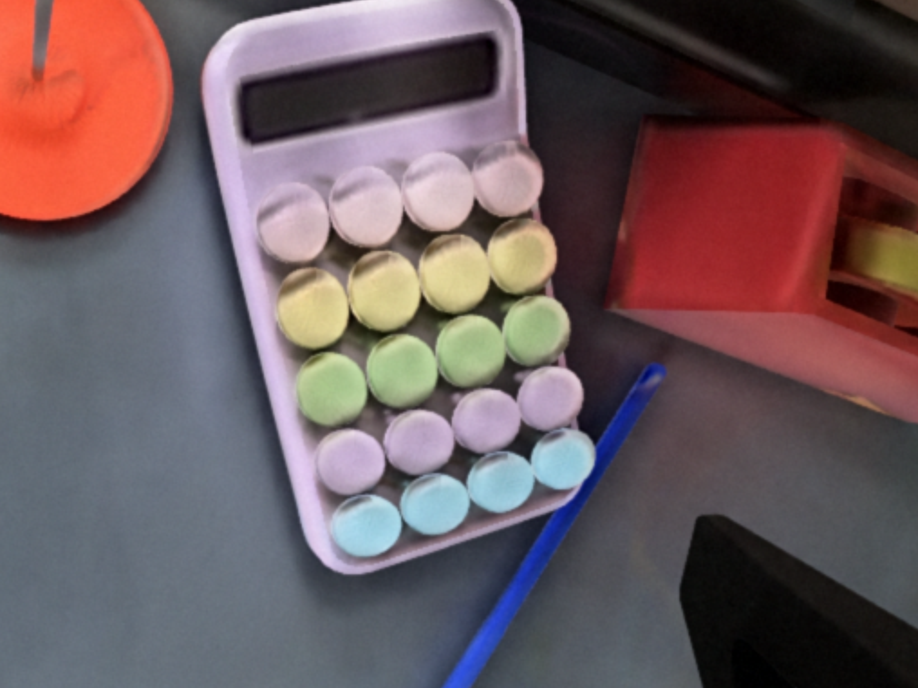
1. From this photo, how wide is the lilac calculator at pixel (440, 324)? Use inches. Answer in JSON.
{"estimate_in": 3.3}
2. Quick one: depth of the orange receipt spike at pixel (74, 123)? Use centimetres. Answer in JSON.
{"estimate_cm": 22.6}
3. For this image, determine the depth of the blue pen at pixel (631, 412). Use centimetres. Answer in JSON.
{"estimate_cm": 28.6}
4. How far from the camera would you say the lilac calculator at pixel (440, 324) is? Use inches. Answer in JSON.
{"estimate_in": 9.9}
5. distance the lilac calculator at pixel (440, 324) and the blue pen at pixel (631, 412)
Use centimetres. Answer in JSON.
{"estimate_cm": 7.7}
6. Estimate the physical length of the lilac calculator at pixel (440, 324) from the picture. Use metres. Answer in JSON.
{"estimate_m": 0.144}
